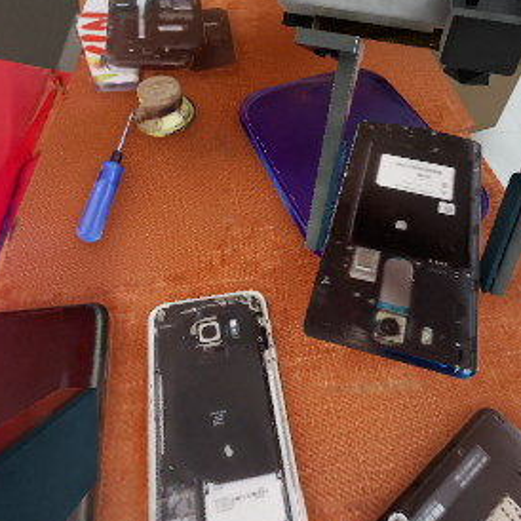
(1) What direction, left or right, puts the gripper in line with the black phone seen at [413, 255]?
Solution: I'm going with right.
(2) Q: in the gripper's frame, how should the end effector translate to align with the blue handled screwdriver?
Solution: That's 5.2 inches left and 3.1 inches up.
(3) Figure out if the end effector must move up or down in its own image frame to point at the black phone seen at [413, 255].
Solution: Up, in the camera frame.
